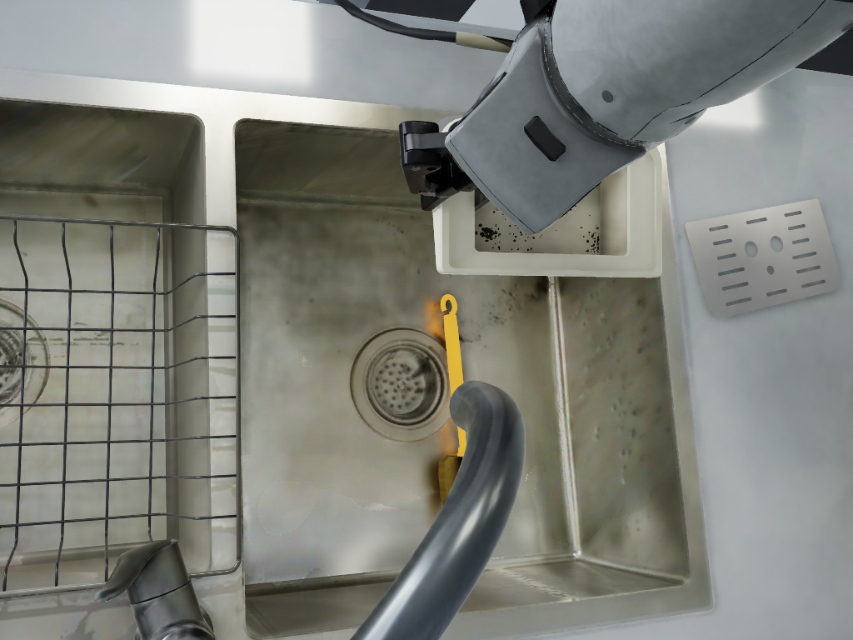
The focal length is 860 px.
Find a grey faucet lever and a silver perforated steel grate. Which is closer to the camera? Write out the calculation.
Grey faucet lever: pixel (154, 570), depth ≈ 51.2 cm
Silver perforated steel grate: pixel (715, 295), depth ≈ 78.3 cm
Compare the depths: 51.2 < 78.3
Closer: grey faucet lever
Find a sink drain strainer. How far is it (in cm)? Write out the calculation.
Position in the image: (416, 393)
Endpoints: (404, 345), (404, 423)
Size in pixels = 423 - 345 = 78 px
Actual size ≈ 7.7 cm
Distance = focal length · actual size / size in pixels = 860 · 7.7 / 78 = 84.9 cm
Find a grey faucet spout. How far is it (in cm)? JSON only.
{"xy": [491, 447], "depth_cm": 31.2}
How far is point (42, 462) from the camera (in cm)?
71.7
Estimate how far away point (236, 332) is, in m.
0.622
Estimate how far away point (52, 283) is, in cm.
74.2
